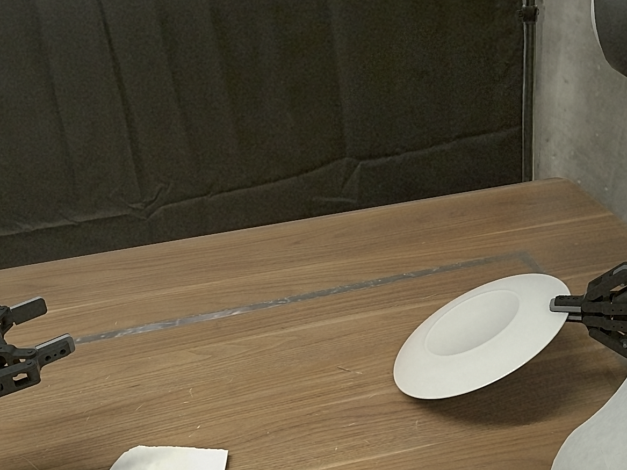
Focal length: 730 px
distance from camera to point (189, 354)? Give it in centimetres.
109.9 centimetres
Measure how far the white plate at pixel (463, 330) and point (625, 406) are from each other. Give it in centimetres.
58.5 centimetres
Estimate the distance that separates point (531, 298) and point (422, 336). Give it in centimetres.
16.4 centimetres
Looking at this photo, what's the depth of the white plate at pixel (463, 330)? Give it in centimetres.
98.2 centimetres
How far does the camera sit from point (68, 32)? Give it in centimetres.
117.9 centimetres
